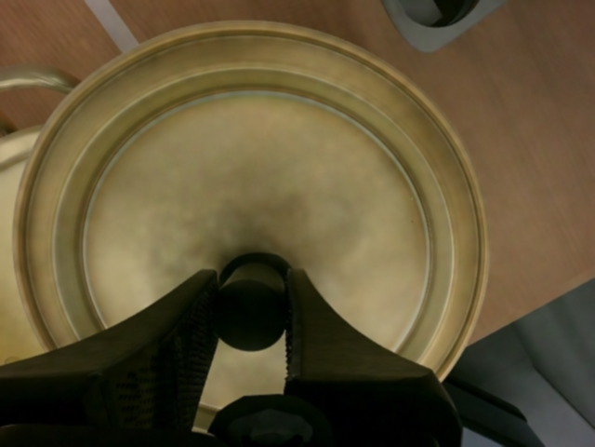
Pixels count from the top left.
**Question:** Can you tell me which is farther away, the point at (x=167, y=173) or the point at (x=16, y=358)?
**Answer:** point at (x=16, y=358)

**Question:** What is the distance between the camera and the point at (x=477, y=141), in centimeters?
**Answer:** 22.8

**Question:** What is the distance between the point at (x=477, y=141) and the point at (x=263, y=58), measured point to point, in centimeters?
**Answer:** 17.0

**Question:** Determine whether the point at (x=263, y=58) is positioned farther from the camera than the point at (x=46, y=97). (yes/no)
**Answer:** No

